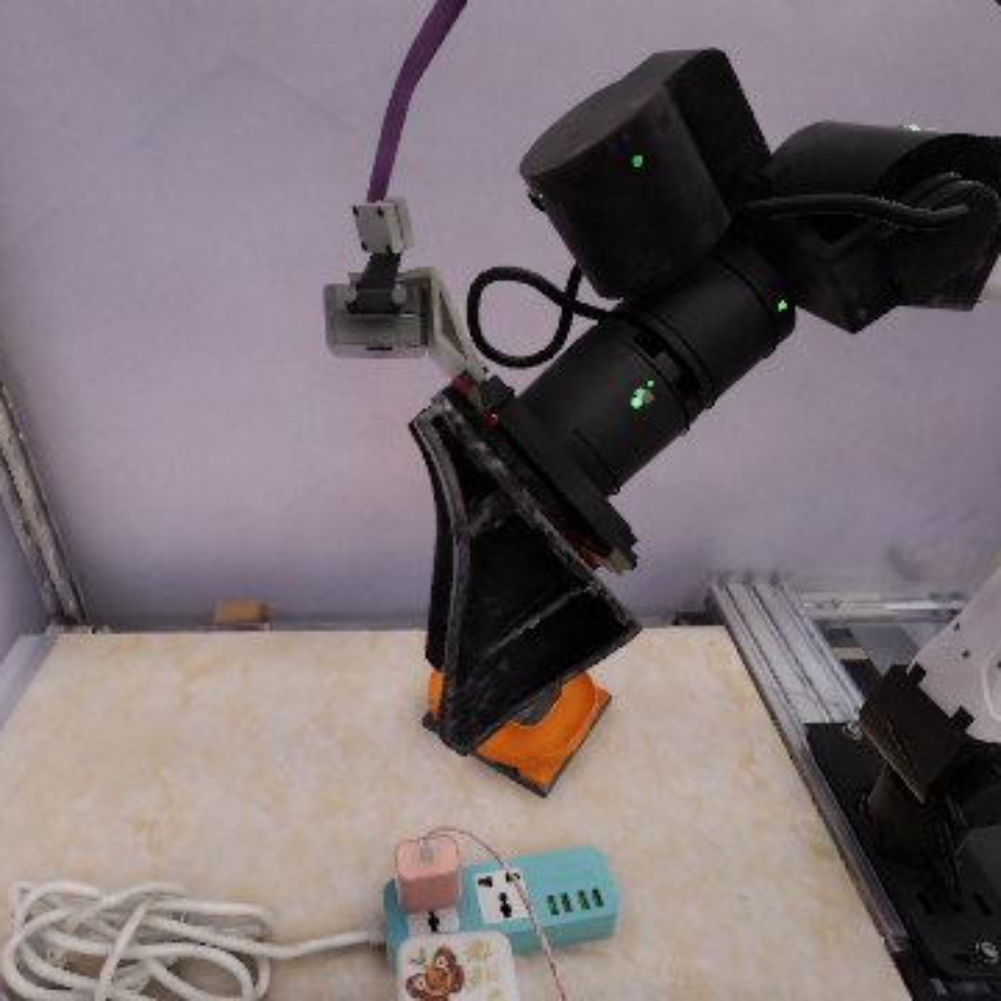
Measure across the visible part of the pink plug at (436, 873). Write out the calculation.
Real span ≈ 4.3 cm
Endpoints: (395, 878), (461, 870)
Span in the image = √((461 - 395)² + (878 - 870)²) = 66 px
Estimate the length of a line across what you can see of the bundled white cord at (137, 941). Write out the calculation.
Real span ≈ 15.2 cm
Endpoints: (8, 939), (263, 944)
Span in the image = √((263 - 8)² + (944 - 939)²) = 255 px
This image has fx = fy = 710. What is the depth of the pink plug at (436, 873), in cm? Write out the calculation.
Distance = focal length × real span / span in the image = 710 × 4.3 / 66 = 46.3 cm
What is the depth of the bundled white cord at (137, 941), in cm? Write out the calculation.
Distance = focal length × real span / span in the image = 710 × 15.2 / 255 = 42.3 cm
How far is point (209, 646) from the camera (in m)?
0.737
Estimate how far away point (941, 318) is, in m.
0.639
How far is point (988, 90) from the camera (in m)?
0.541
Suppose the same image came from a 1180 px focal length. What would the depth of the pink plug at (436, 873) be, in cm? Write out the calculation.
Distance = focal length × real span / span in the image = 1180 × 4.3 / 66 = 76.9 cm
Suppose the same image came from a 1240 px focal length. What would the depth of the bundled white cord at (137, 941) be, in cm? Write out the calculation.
Distance = focal length × real span / span in the image = 1240 × 15.2 / 255 = 73.9 cm
